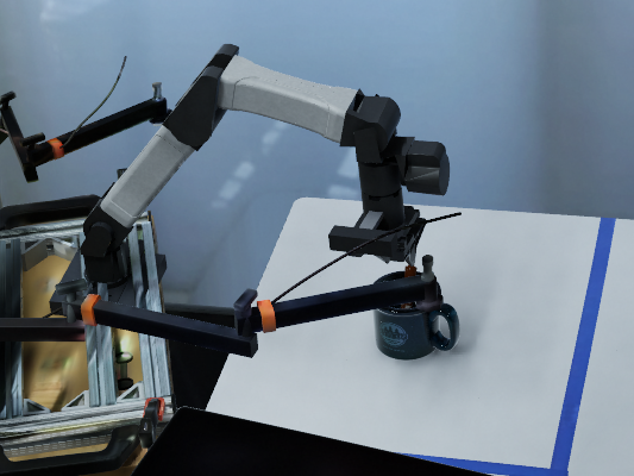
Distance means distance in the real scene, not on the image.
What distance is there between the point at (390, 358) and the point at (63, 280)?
0.5 m.
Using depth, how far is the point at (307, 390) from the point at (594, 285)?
0.5 m.
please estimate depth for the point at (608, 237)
3.1 m.
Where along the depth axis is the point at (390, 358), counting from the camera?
2.9 m.
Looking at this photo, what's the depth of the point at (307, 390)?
2.9 m.
